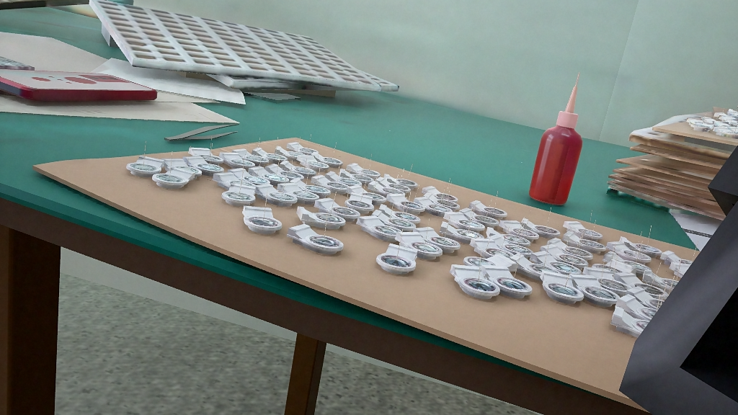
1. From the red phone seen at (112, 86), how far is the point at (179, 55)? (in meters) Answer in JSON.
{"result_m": 0.245}
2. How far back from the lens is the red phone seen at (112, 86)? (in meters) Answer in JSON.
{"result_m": 0.619}
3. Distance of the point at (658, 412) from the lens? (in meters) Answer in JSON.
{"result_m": 0.080}
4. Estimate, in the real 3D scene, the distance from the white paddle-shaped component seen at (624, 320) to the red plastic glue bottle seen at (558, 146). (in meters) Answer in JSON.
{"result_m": 0.305}
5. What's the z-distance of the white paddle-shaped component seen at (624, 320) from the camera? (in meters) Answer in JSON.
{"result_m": 0.285}
